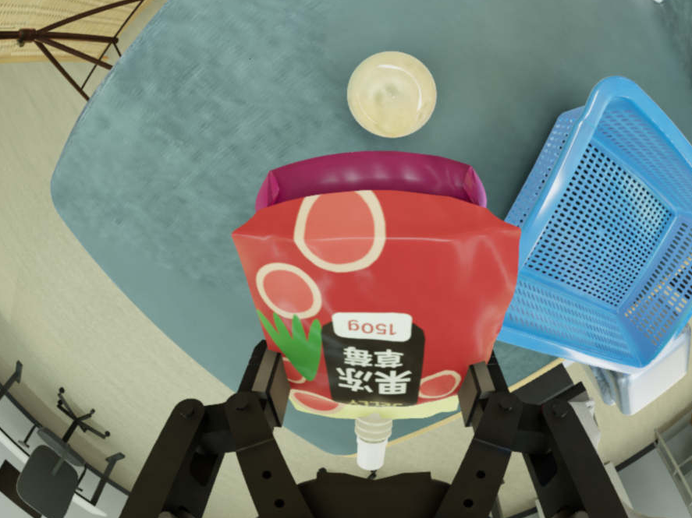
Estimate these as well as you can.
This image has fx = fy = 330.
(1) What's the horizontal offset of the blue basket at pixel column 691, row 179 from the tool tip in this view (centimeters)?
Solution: Estimate: 35.5 centimeters to the right.
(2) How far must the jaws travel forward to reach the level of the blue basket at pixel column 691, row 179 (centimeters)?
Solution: Close to 14.4 centimeters.
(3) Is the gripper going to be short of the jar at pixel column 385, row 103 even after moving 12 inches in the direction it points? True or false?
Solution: False
